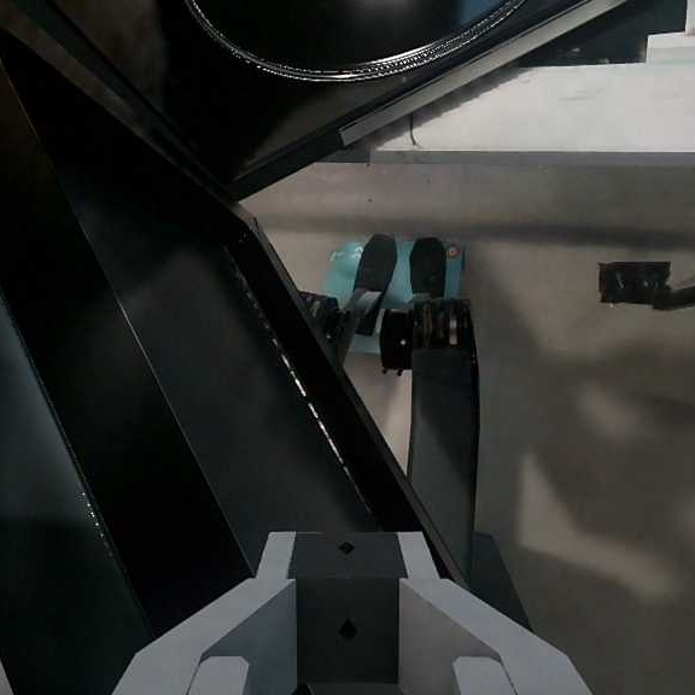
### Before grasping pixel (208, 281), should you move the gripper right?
No.

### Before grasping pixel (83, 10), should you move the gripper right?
No.

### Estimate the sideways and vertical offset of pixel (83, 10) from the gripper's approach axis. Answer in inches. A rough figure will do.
Move the gripper 5 inches to the left and 8 inches up.

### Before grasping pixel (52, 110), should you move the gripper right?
No.

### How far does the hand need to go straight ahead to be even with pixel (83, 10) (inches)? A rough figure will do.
Something like 6 inches.

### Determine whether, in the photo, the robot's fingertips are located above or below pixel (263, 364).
In the photo, the robot's fingertips are below pixel (263, 364).

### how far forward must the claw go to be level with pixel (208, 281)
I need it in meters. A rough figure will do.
Estimated 0.19 meters.

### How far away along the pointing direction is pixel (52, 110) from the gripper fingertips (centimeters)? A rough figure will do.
Still 10 centimeters.

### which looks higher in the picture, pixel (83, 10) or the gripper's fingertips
In the picture, pixel (83, 10) appears higher than the gripper's fingertips.

